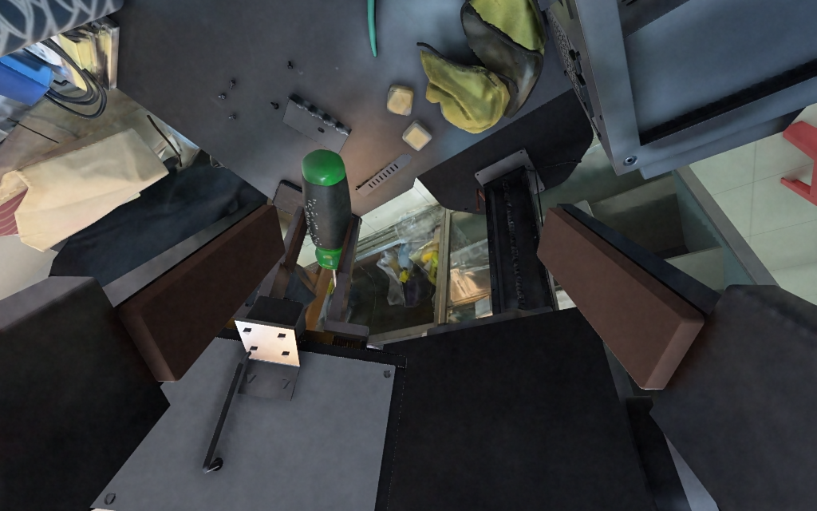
What is the remaining forward travel for the fingers to reach the crumpled yellow fabric at (479, 89) in cm?
30.2 cm
How far is the yellowish rounded block at (397, 97) from the end of the gripper fingers in cm?
36.0 cm
How much more forward travel do the fingers need to be level with the point at (667, 468) in cm?
6.3 cm
In image terms, is the crumpled yellow fabric at (479, 89) left of the end effector?
no
